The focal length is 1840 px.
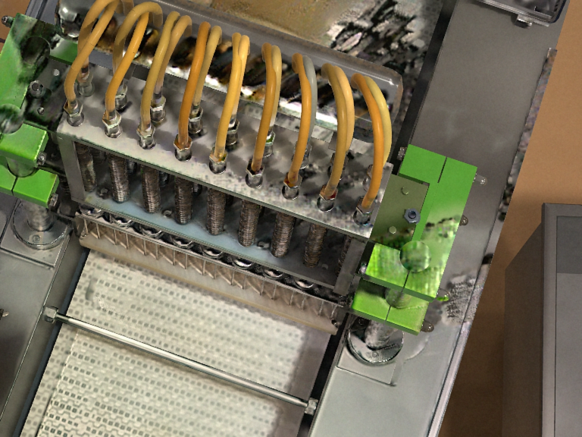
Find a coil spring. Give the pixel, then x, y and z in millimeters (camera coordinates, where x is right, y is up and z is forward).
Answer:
(214, 207), at (-95, 14, 2285)

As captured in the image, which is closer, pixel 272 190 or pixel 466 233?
pixel 272 190

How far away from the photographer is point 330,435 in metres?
2.597

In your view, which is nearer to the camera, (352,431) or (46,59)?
(46,59)

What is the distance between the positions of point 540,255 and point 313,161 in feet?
3.626

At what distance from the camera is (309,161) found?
215.2cm

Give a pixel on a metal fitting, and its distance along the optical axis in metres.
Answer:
[114, 133], 2.136 metres

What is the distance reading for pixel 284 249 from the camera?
237.5 centimetres

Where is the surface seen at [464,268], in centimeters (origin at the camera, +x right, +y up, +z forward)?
(25.1, -7.3, 266.3)

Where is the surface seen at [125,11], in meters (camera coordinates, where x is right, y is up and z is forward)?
(-0.186, 0.233, 2.071)

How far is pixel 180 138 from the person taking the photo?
207.1cm

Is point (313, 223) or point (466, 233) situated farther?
point (466, 233)

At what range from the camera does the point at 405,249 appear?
7.034ft

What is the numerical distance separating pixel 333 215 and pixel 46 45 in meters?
0.399

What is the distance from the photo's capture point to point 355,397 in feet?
8.569

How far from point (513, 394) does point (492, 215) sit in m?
0.769

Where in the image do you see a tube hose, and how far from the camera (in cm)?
[145, 94], 200.8 cm

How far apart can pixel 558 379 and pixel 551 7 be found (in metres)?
1.013

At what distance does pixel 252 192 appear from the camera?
7.019 ft

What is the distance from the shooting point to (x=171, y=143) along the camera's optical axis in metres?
2.150
